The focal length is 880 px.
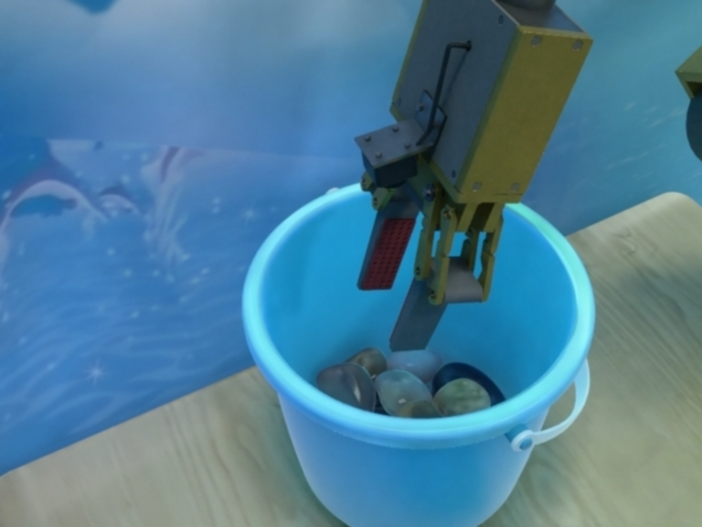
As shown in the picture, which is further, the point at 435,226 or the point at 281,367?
the point at 281,367

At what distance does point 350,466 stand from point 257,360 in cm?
8.9

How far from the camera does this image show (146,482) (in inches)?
25.92

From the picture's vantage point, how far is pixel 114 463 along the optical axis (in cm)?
67.1

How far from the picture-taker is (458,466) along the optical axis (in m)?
0.522

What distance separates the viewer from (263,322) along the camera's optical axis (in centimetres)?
53.2

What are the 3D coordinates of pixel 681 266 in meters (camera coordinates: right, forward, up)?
(0.300, 0.800, -0.003)

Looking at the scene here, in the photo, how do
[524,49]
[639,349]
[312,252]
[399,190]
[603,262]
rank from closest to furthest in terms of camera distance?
[524,49], [399,190], [312,252], [639,349], [603,262]

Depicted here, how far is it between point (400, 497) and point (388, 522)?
4.5 centimetres

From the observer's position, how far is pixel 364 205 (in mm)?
620

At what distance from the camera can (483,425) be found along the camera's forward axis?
1.565 ft

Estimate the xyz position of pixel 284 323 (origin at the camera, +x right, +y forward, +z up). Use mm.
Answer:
(-46, 618, -42)

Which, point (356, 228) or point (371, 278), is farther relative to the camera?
point (356, 228)

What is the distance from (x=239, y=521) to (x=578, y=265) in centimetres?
30.0

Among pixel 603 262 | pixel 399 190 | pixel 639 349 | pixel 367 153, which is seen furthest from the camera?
pixel 603 262

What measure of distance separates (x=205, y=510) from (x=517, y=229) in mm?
302

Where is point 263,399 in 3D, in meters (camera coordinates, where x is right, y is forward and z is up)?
(-0.070, 0.709, -0.109)

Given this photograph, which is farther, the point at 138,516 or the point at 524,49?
the point at 138,516

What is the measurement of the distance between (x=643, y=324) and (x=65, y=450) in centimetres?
48.5

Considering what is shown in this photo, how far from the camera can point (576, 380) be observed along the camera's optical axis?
580 mm

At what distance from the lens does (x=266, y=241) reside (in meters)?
0.579

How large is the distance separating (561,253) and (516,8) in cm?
20.2

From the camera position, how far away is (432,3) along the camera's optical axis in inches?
17.92
